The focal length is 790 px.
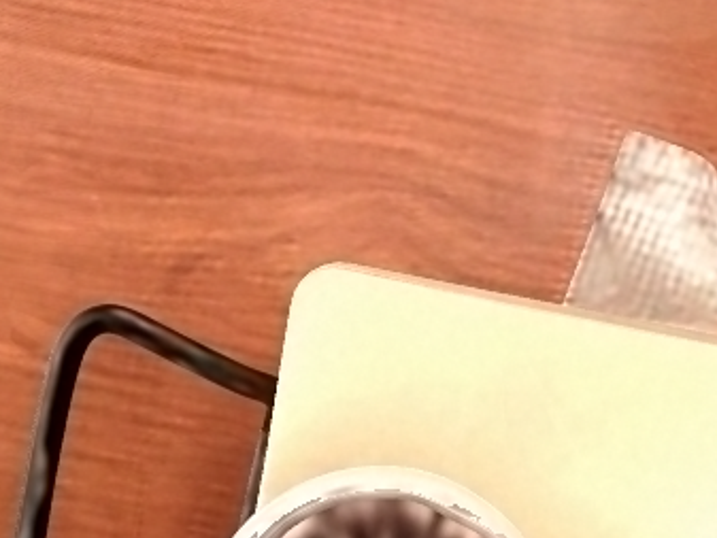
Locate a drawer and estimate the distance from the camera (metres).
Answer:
[226,366], 0.191 metres

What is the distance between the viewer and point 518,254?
0.779ft

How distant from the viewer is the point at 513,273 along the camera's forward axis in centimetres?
23.7

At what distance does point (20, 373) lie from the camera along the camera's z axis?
234 millimetres

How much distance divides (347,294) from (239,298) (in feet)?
0.355

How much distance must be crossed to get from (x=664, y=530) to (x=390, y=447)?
48 mm

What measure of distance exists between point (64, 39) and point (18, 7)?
0.017 meters

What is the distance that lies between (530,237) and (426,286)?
0.367 feet

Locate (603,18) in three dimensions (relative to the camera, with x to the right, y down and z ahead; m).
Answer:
(0.075, -0.077, 0.239)

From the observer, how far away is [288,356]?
0.132 m

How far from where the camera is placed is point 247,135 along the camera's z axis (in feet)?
0.775

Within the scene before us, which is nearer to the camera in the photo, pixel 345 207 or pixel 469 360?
pixel 469 360

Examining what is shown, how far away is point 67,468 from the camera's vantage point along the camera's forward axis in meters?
0.234

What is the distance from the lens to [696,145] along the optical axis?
239 mm

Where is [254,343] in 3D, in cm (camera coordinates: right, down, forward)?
(-3.1, 2.2, 23.5)

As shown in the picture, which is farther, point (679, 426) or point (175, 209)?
point (175, 209)

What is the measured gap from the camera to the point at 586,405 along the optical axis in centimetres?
13.4
